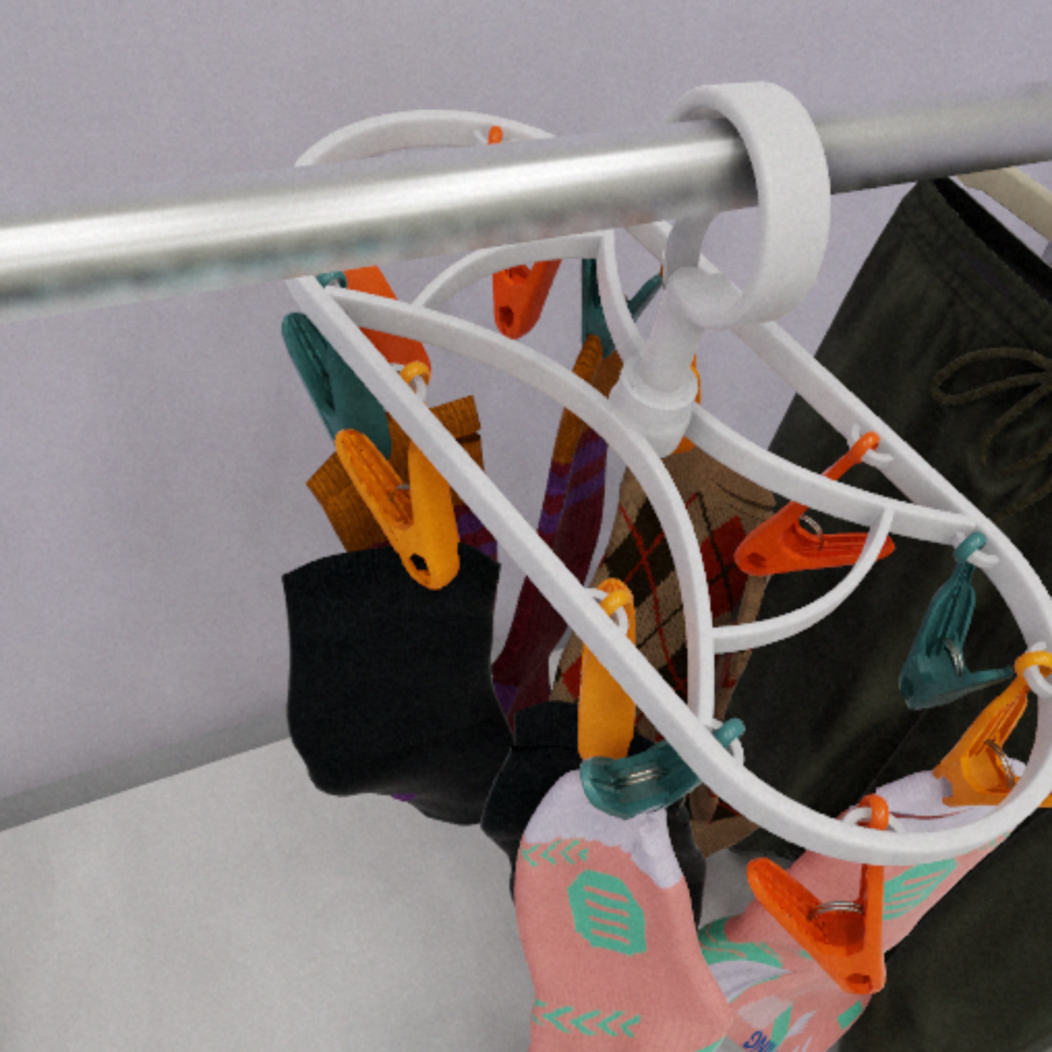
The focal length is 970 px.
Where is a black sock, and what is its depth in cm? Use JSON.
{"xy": [353, 655], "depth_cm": 35.9}
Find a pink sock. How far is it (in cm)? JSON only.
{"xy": [630, 906], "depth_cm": 33.8}
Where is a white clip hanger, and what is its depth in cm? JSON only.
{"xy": [363, 357], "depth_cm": 28.1}
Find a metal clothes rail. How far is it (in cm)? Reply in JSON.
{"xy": [545, 185], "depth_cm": 19.4}
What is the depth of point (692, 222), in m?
0.244
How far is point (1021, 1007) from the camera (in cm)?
50.2
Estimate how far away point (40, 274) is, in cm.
16.2
